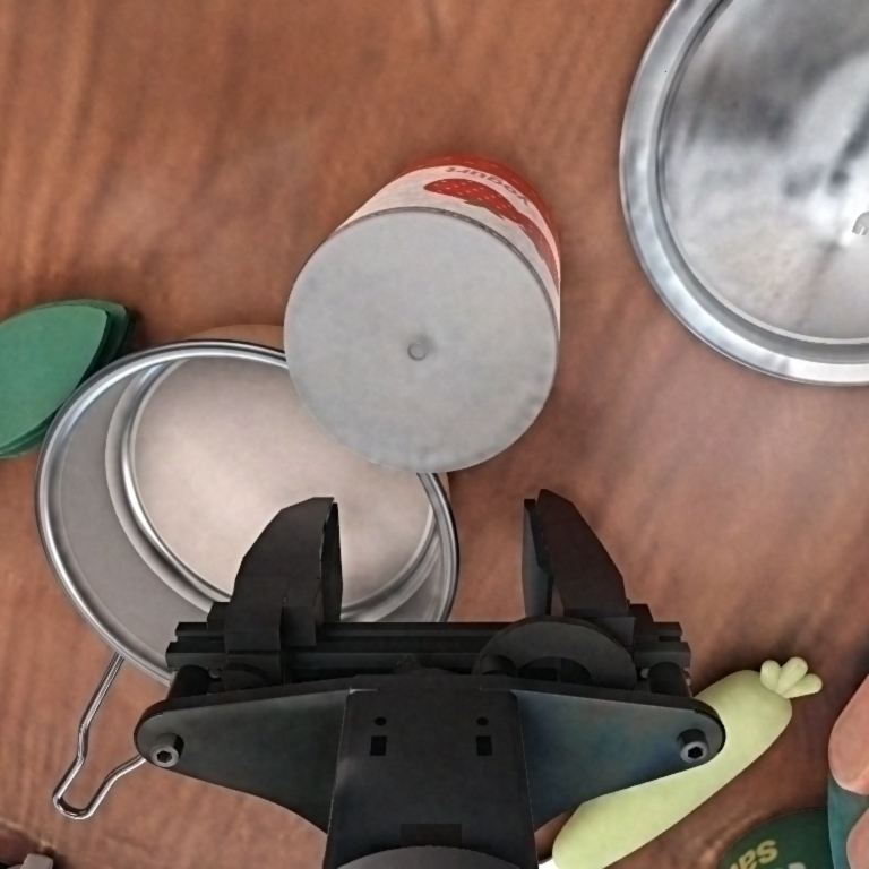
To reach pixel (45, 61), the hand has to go left.
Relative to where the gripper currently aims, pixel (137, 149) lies 3 inches left and 3 inches up.
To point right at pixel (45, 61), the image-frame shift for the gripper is up.
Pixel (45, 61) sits 7 inches from the camera.
